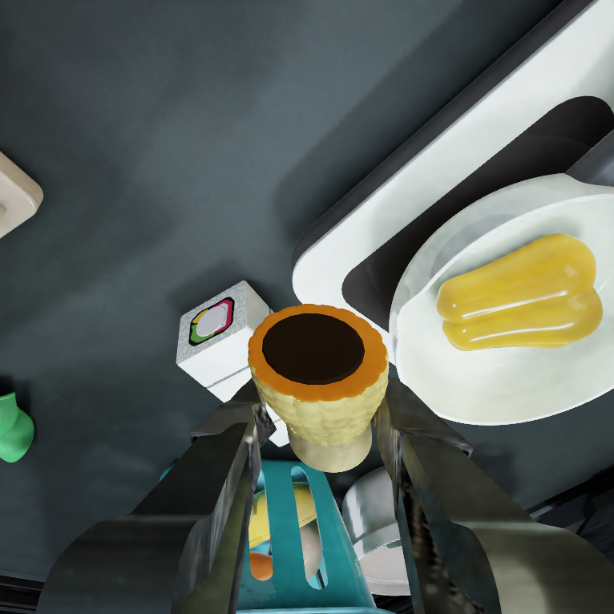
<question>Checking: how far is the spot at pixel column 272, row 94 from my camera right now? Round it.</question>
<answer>8 in.</answer>
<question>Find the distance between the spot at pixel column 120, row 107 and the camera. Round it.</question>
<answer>8 in.</answer>
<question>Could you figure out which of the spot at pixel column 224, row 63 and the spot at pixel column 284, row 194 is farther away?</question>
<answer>The spot at pixel column 284, row 194.</answer>
